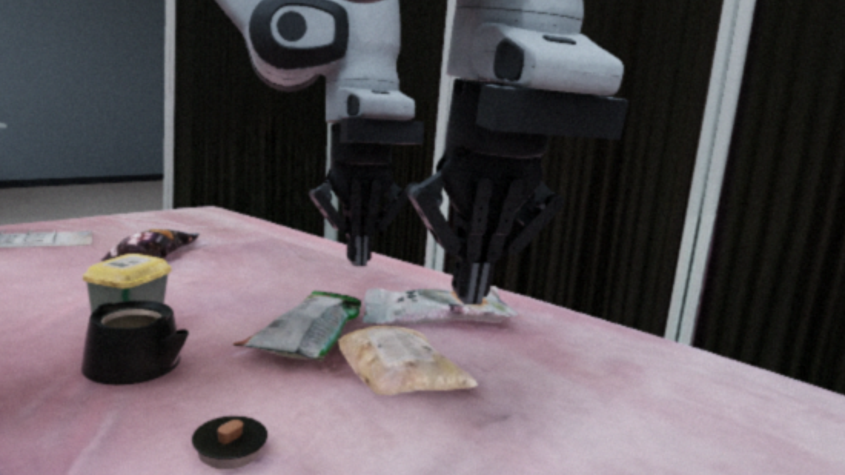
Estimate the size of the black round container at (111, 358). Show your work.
True size ≈ 9.3 cm
Edge pixels: (86, 336), (181, 350)
Apparent size = √((181 − 86)² + (350 − 336)²) = 96 px
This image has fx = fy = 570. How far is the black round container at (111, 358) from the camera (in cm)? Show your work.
Depth = focal length × true size / apparent size = 570 × 9.3 / 96 = 55.2 cm
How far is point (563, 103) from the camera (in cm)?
34.4
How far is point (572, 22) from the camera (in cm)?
37.0
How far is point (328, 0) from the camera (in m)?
0.631
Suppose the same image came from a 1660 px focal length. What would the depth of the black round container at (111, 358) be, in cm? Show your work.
Depth = focal length × true size / apparent size = 1660 × 9.3 / 96 = 160.8 cm
